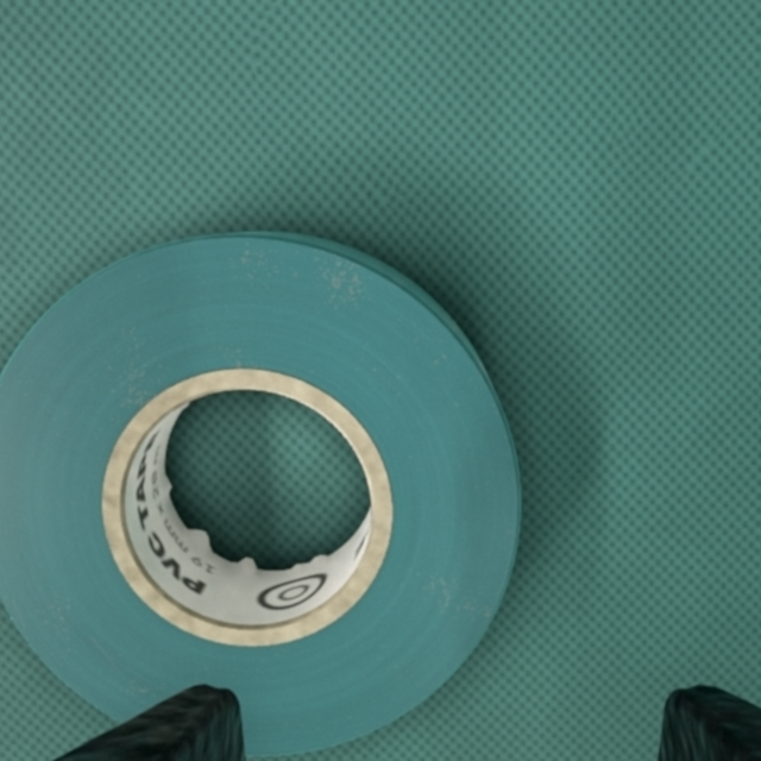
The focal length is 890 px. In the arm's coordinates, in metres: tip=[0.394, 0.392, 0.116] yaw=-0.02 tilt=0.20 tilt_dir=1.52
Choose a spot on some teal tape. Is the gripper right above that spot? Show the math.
Teal tape: at (358, 641)
Going straight down, the gripper lands at: (442, 578)
Error right in the picture: about -0.012 m
Error up in the picture: about -0.009 m
Picture right, in the arm's axes = (cos(yaw), sin(yaw)) = (cos(-0.02), sin(-0.02)) = (1.000, -0.020)
Picture up, in the arm's axes = (-sin(yaw), cos(yaw)) = (0.020, 1.000)
Move = error right * picture right + error up * picture up = -0.012 * (1.000, -0.020) + (-0.009) * (0.020, 1.000) = (-0.012, -0.009) m
Goal = tip + move = (0.394, 0.392) + (-0.012, -0.009) = (0.382, 0.383) m
Distance to move = sqrt((-0.012)^2 + (-0.009)^2) = 0.015 m
Lined up (within 0.02 m)? 0.015 < 0.02, so yes
